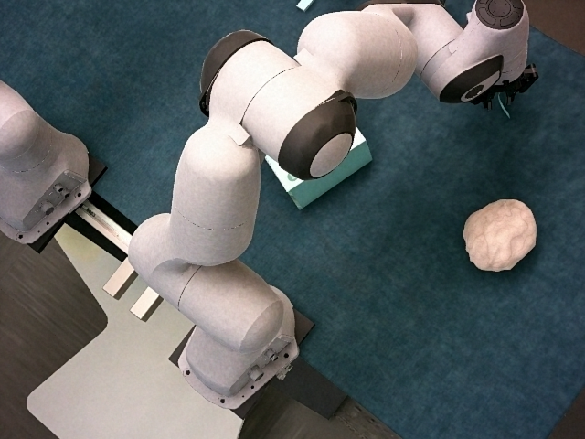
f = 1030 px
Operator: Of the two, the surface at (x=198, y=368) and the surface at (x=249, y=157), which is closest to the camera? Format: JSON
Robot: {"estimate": "surface at (x=249, y=157)"}
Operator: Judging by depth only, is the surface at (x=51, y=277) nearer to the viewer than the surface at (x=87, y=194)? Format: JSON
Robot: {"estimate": false}
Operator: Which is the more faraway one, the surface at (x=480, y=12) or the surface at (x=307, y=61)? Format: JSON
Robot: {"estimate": "surface at (x=480, y=12)"}
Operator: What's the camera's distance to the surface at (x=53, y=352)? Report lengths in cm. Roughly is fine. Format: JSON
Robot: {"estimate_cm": 264}
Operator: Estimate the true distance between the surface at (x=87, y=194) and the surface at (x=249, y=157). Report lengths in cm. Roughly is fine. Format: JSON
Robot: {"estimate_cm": 74}
